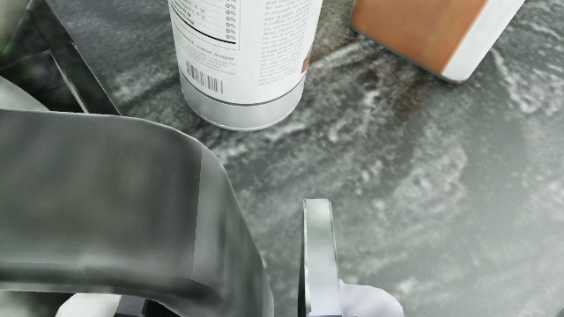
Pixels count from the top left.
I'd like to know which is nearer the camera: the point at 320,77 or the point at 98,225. The point at 98,225.
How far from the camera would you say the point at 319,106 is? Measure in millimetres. 285 mm.
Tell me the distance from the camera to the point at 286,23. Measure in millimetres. 201 mm.
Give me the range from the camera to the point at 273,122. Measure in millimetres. 273 mm.
